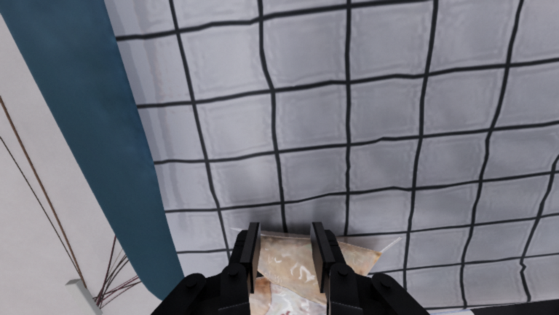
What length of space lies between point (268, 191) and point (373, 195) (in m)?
0.076

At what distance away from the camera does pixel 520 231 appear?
0.158 metres

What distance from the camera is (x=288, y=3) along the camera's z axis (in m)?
0.107

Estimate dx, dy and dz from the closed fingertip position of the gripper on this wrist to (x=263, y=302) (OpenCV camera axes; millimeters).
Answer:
(-16, 50, 9)

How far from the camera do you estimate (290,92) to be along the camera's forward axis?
0.123 m

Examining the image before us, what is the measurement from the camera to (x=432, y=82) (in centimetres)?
12.4

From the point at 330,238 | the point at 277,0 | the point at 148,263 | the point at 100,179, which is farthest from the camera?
the point at 148,263

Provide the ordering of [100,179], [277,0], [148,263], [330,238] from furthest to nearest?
[148,263] → [100,179] → [330,238] → [277,0]

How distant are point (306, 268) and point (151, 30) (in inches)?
6.84

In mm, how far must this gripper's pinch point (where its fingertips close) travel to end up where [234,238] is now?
44

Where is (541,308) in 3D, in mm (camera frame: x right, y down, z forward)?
(278, 160, 216)

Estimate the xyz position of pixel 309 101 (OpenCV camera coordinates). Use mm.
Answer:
(19, -34, 125)

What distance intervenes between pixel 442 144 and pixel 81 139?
9.72 inches

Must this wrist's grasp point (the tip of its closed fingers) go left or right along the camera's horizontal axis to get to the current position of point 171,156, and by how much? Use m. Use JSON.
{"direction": "left", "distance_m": 0.079}

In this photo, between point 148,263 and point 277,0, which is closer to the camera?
point 277,0

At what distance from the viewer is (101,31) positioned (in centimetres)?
12.0

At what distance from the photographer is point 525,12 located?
0.369ft

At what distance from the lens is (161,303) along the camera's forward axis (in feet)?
0.279

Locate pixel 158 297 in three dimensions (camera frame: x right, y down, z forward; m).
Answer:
(-0.112, 0.129, 0.189)

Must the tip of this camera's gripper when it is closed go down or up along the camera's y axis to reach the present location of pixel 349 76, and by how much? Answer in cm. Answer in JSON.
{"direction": "up", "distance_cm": 10.3}

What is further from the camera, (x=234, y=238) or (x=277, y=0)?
(x=234, y=238)

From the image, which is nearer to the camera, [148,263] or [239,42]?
[239,42]

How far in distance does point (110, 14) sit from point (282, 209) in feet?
0.518

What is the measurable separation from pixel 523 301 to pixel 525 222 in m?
0.070

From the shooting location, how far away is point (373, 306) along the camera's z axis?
0.093m

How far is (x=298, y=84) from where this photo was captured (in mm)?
122

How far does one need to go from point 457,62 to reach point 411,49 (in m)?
0.030
